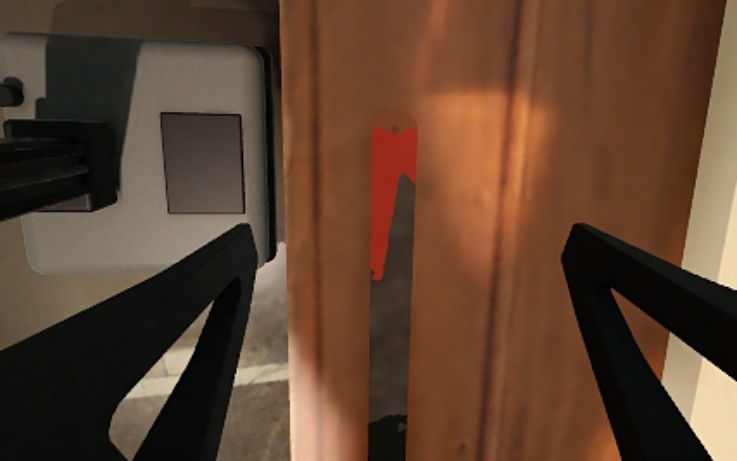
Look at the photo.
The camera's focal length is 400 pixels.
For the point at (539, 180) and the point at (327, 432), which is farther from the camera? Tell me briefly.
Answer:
I'd go with the point at (327, 432).
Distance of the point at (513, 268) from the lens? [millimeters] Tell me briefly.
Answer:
I'd say 202 millimetres.
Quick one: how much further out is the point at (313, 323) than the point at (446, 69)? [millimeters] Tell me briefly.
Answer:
The point at (313, 323) is 35 millimetres farther back.
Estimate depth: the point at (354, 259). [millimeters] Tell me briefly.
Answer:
Roughly 202 millimetres.
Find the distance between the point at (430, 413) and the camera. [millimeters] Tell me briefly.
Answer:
I'd estimate 226 millimetres.
